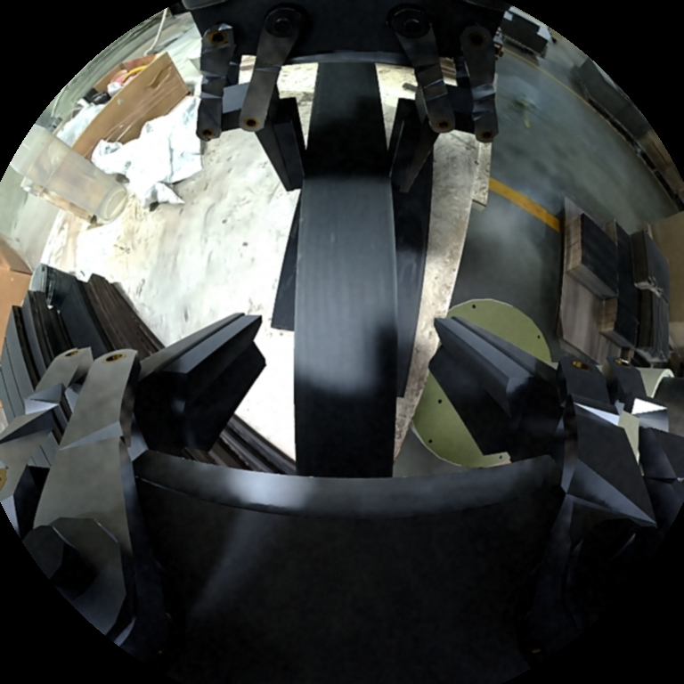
the white rag at pixel (144, 161) depth (centimeters) = 24.2
range to the spot at pixel (432, 160) (centimeters) = 26.0
the tall cloudy plastic bottle at pixel (103, 194) camera range (centimeters) = 22.8
depth of the black board at pixel (360, 361) (centimeters) = 11.9
farther from lens, the spot at pixel (389, 176) or the dark board at pixel (110, 335) = dark board at pixel (110, 335)
3D dist the tall cloudy plastic bottle at pixel (103, 194) to the white rag at pixel (144, 161) (centimeters) = 8.1
the spot at pixel (429, 205) range from camera (centimeters) = 25.8
deeper of the spot at pixel (300, 330) and the spot at pixel (78, 372) = spot at pixel (300, 330)
